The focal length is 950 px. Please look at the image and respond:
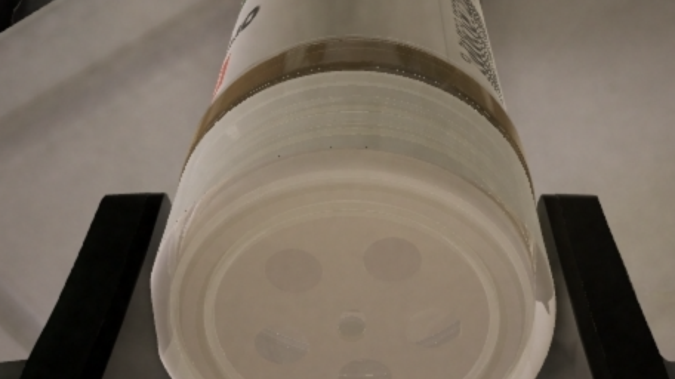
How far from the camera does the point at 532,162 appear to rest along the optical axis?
21.8 cm

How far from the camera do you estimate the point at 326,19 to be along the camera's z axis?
4.70 inches

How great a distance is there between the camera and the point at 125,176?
220mm

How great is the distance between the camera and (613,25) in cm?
19.9

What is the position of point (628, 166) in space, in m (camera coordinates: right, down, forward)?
(0.067, -0.005, 0.218)

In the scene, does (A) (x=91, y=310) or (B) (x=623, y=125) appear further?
(B) (x=623, y=125)

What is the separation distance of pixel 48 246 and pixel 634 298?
0.171 m

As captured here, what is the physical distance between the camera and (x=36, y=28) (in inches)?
7.93

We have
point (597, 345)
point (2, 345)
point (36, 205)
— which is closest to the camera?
point (597, 345)

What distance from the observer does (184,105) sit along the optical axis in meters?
0.210

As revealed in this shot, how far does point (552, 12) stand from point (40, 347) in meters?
0.142

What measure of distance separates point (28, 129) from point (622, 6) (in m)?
0.132

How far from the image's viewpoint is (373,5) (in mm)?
123

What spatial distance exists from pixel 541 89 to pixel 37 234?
0.401 ft

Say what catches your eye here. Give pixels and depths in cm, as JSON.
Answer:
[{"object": "container", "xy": [318, 308], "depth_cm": 10.0}]

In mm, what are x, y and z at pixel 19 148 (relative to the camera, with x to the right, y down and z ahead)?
(-72, -9, 217)

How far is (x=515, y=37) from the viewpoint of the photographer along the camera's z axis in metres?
0.201

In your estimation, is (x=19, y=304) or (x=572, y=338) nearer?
(x=572, y=338)
